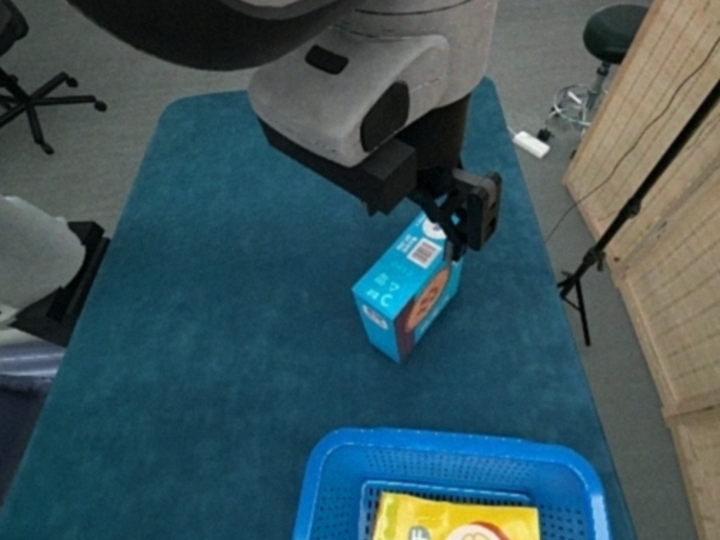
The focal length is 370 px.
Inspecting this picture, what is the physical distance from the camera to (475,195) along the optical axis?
22.8cm

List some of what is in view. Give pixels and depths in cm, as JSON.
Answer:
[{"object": "stool", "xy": [610, 45], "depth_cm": 122.8}]

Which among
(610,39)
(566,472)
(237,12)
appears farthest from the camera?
(610,39)

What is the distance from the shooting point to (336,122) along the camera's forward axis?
15.3 cm

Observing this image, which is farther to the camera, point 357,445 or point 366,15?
point 357,445

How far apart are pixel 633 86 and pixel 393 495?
1.349m

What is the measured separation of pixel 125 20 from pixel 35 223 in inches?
24.74

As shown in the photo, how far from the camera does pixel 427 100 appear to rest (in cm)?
17.3

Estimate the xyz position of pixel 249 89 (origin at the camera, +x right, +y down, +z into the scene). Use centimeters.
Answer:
(-4.9, -8.4, 17.7)

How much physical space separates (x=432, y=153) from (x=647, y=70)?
1242mm

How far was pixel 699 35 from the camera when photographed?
81.5 cm

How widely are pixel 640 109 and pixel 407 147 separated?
1.293 meters

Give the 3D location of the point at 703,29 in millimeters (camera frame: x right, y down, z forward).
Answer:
(844, -587, 802)

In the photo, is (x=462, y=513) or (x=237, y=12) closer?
(x=237, y=12)

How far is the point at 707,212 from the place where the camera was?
0.855 metres

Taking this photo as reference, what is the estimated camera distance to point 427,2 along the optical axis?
0.142m

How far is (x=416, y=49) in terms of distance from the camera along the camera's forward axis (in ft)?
0.496

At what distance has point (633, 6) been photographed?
1.288 meters
